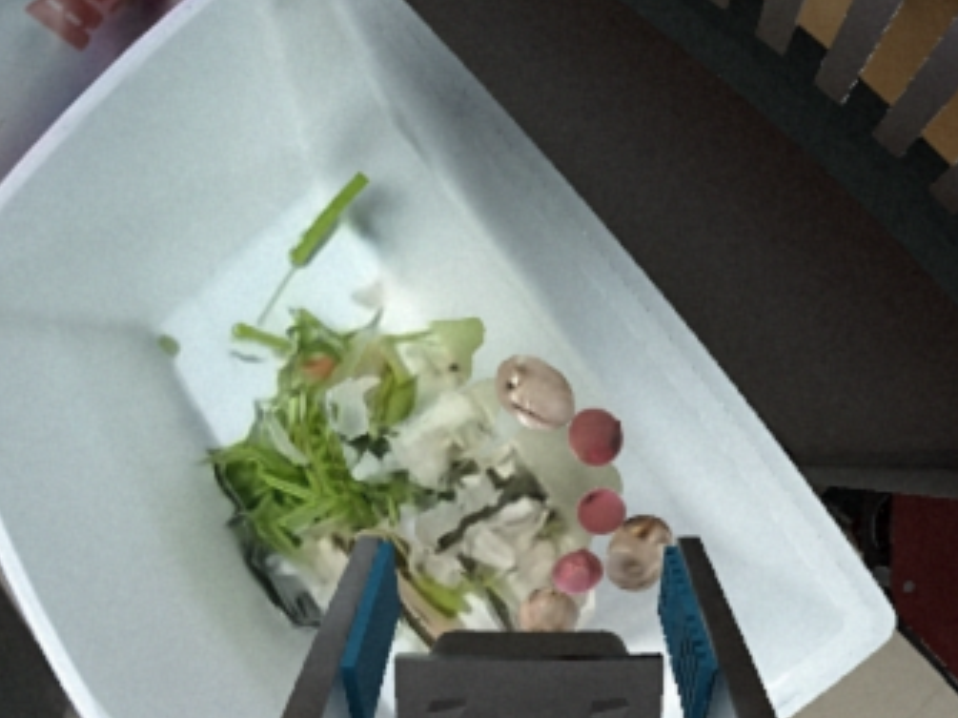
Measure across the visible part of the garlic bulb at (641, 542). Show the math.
True span ≈ 6.6 cm
Opposite edges: (622, 588), (653, 515)
Span in the image = √((653 − 622)² + (588 − 515)²) = 79 px
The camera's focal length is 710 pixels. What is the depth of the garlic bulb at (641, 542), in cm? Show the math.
Distance = focal length × true span ÷ span in the image = 710 × 6.6 ÷ 79 = 59.3 cm
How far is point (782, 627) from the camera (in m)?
0.367
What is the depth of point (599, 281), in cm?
35.1
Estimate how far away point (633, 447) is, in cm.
62.1
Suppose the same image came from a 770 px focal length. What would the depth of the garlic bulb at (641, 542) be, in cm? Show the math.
Distance = focal length × true span ÷ span in the image = 770 × 6.6 ÷ 79 = 64.3 cm
